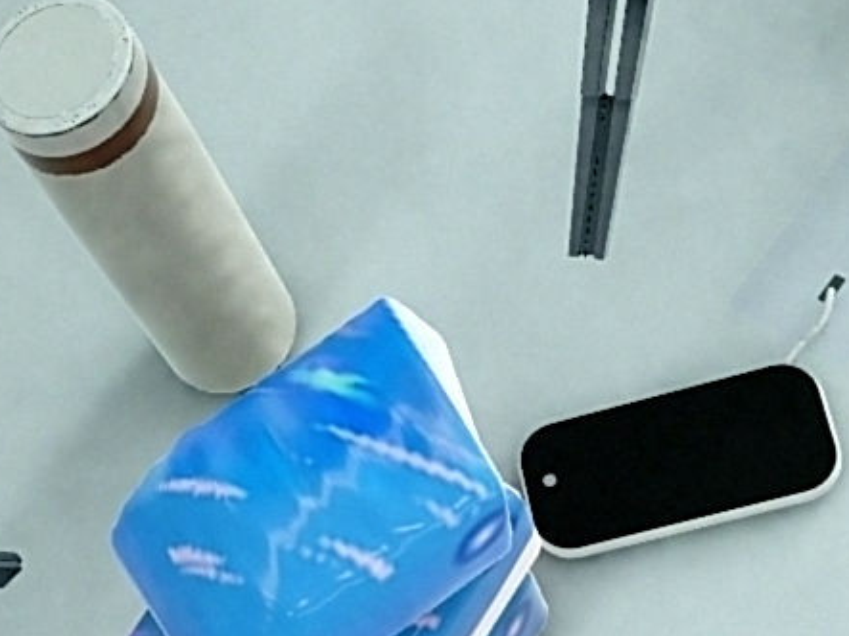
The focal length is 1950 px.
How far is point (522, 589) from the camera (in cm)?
76.5
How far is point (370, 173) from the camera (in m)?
0.916
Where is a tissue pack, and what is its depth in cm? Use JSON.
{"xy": [298, 581], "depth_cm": 66.7}
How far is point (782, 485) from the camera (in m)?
0.789
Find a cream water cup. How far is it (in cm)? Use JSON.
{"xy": [190, 315], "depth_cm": 82.3}
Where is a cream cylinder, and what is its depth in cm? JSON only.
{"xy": [56, 119], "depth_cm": 70.0}
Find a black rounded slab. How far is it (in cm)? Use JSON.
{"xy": [750, 454], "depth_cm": 79.8}
